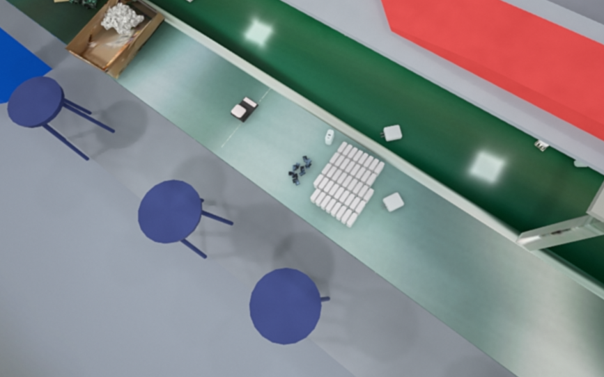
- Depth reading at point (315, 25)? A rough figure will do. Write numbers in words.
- Five feet.
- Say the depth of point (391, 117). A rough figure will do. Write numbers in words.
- Five feet.
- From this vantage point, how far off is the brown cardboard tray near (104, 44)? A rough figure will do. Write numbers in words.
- Five feet.
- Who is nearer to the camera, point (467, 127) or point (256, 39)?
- Point (467, 127).
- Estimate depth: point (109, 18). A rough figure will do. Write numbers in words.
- Five feet.
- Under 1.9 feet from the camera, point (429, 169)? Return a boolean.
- False
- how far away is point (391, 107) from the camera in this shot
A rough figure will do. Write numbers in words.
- Five feet.
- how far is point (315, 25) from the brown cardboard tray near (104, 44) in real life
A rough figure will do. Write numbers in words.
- Three feet.
